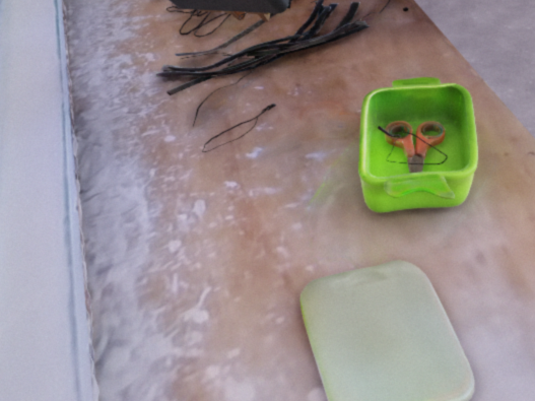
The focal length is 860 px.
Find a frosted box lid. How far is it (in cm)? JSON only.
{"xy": [383, 322], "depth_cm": 72.8}
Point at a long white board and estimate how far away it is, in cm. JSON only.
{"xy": [9, 350], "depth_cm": 72.7}
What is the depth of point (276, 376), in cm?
71.8
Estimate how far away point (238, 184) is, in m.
0.931
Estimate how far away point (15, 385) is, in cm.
69.6
